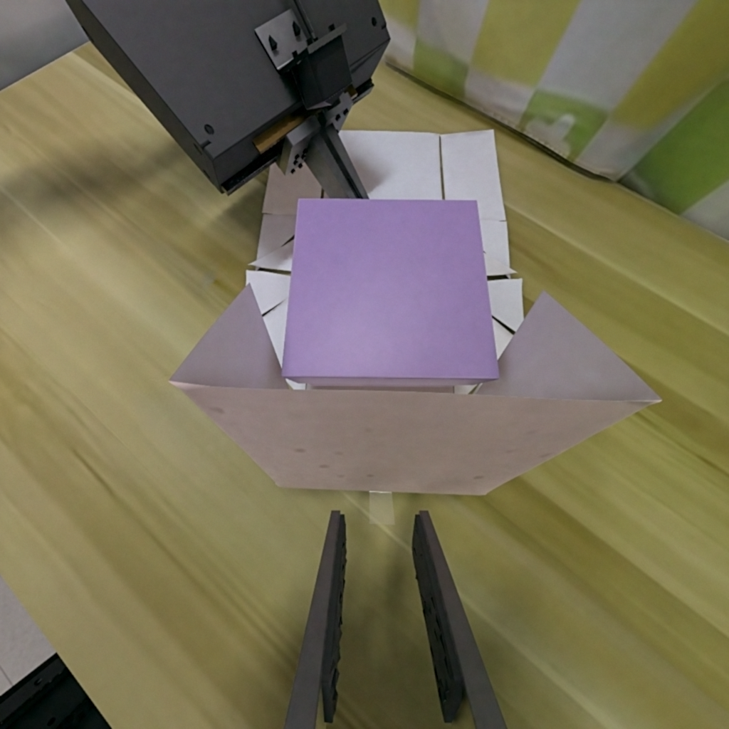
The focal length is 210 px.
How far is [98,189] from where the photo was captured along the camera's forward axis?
0.720 feet

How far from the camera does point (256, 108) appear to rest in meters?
0.124

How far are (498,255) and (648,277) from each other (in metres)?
0.145

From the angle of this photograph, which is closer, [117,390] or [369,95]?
[117,390]

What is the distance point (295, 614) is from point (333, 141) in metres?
0.330

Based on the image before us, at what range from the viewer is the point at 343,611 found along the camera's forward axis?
0.141 metres

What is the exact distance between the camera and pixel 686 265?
203mm

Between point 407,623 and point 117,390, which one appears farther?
point 117,390

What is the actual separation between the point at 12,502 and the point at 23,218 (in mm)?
267

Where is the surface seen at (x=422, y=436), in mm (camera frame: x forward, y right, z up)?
(67, 19, -23)

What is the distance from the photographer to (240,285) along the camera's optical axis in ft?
0.641

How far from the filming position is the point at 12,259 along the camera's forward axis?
200 millimetres

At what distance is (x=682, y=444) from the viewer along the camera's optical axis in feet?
0.546

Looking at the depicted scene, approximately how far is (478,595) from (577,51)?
1.448ft

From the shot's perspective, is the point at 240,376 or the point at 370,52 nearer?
the point at 240,376

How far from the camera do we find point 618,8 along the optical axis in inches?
6.25

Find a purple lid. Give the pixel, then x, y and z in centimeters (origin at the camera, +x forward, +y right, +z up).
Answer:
(378, 278), at (12.6, 0.8, 5.1)

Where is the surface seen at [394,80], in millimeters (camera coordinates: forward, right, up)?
(260, 37, 351)
